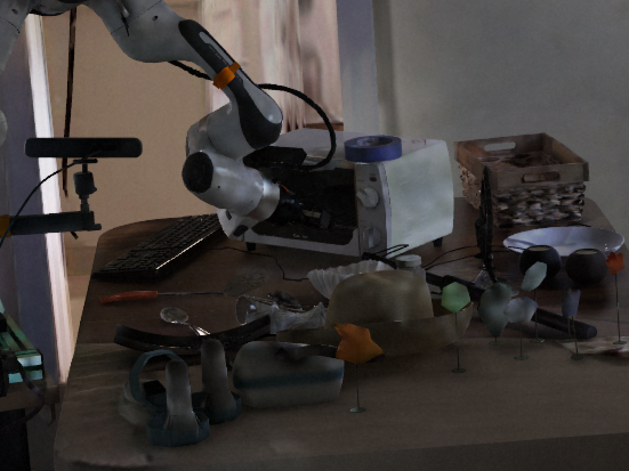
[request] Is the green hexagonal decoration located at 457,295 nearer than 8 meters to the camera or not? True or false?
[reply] True.
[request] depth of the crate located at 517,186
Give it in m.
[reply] 4.56
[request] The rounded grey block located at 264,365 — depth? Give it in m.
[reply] 3.55
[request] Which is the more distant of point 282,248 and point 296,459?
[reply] point 282,248
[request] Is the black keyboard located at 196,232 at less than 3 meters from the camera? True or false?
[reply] False.
